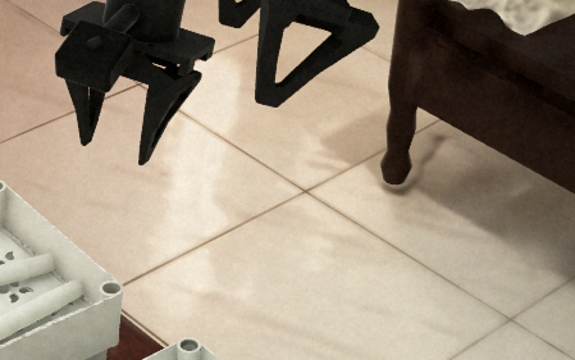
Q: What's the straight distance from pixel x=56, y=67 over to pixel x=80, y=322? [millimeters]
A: 222 millimetres
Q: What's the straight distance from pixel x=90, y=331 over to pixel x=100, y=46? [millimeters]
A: 250 millimetres
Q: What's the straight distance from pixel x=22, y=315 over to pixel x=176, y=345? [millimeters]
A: 123 millimetres
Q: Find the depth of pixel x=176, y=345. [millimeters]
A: 1215 millimetres
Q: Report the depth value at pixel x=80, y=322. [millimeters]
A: 1189 millimetres
